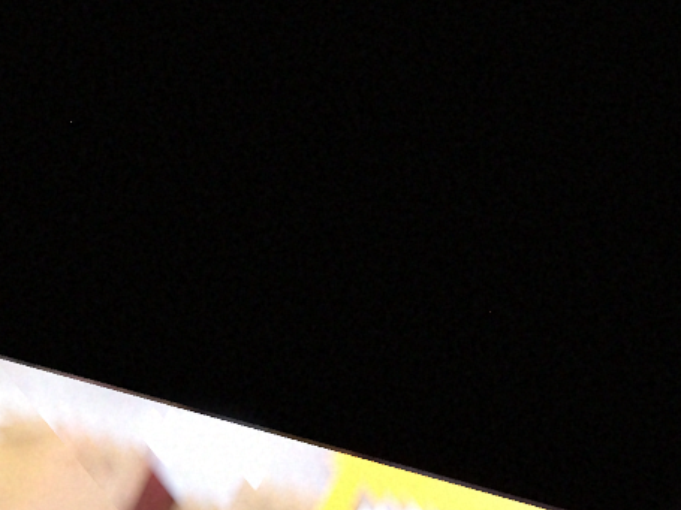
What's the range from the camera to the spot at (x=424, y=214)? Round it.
4ft.
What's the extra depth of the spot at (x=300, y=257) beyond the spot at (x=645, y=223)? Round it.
1ft.
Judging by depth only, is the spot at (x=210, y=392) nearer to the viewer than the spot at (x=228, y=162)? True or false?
False.
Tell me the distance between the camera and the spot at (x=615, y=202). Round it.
4ft.
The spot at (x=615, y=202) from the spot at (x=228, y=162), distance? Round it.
3ft.
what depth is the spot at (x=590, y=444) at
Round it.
6ft.
